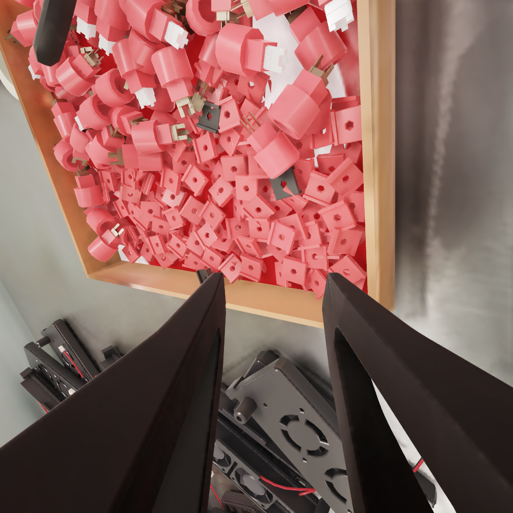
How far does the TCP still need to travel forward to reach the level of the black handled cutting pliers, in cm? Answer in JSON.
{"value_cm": 10.0}
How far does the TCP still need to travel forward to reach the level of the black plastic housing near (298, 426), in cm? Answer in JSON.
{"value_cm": 2.9}
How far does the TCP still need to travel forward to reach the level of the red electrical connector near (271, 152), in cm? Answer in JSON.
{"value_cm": 7.1}
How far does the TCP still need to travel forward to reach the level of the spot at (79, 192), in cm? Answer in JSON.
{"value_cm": 14.0}
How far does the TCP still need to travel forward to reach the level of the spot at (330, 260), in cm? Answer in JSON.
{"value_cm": 6.8}
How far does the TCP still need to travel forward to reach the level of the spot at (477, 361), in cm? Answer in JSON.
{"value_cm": 2.8}
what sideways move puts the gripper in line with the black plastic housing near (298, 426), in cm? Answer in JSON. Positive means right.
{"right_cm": 2.2}
